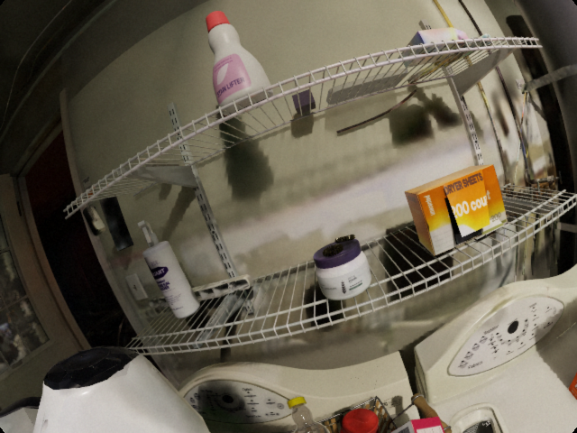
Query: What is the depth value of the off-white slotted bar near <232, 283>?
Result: 0.662m
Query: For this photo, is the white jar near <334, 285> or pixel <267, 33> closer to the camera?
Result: the white jar near <334, 285>
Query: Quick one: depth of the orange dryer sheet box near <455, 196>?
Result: 0.372m
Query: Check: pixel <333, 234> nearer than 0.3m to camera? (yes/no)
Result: no
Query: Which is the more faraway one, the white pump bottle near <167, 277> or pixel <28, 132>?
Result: pixel <28, 132>
